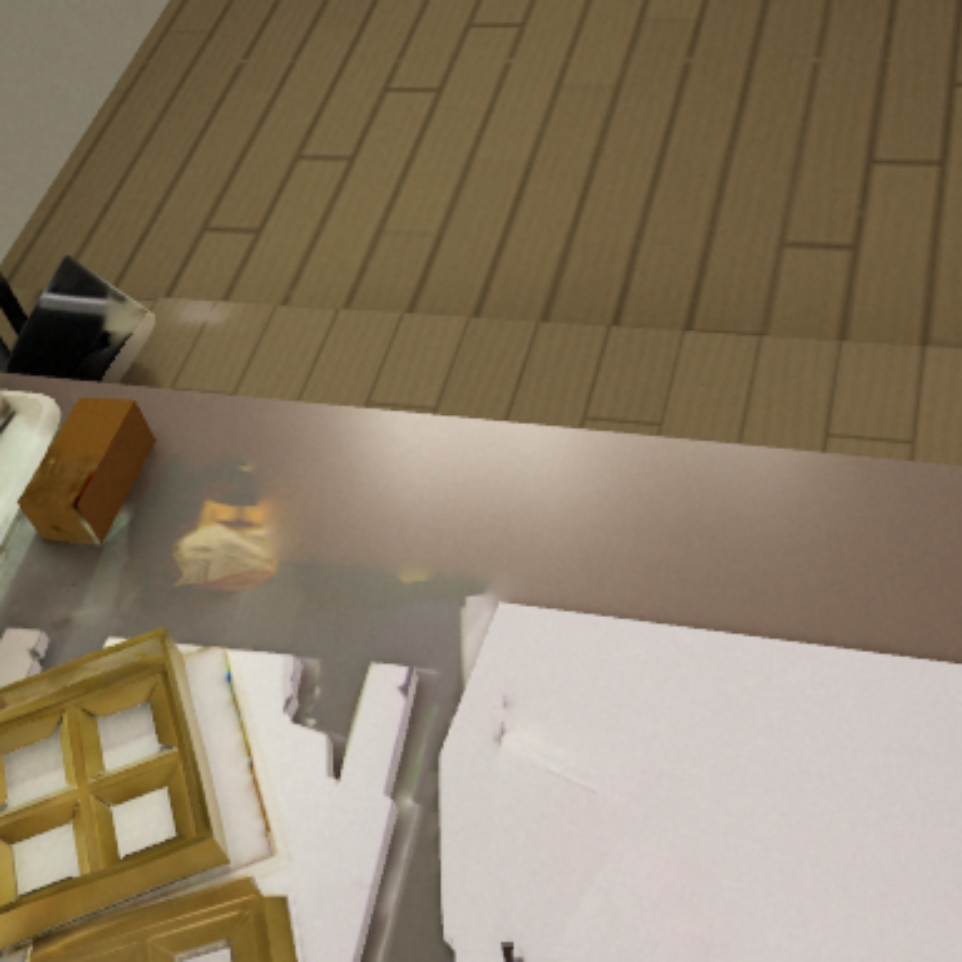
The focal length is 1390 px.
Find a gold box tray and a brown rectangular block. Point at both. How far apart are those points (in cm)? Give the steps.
Gold box tray: pixel (46, 858), depth ≈ 142.4 cm
Brown rectangular block: pixel (98, 447), depth ≈ 169.9 cm
Offset in the image plane ≈ 42.7 cm
Depth offset = 169.9 - 142.4 = 27.5 cm
Straight-line distance = √(offset in the image plane² + depth offset²) = √(42.7² + 27.5²) = 50.8 cm
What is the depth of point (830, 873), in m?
1.259
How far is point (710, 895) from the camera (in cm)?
126.9
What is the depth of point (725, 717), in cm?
137.7
